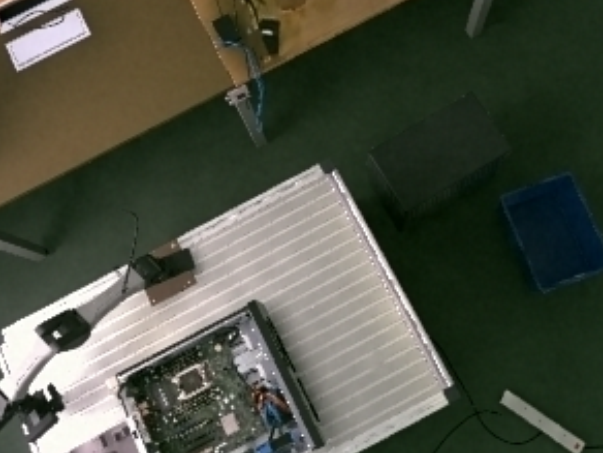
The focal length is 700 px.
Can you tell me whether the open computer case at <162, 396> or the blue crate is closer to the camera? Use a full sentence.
The open computer case at <162, 396> and the blue crate differ in depth, and the closer of them is the open computer case.
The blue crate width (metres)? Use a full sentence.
The span of the blue crate from edge to edge is 0.33 m.
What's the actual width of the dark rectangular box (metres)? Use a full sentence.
The width of the dark rectangular box is 0.54 m.
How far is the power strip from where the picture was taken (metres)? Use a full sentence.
By my estimate, the power strip is 2.67 m from the camera.
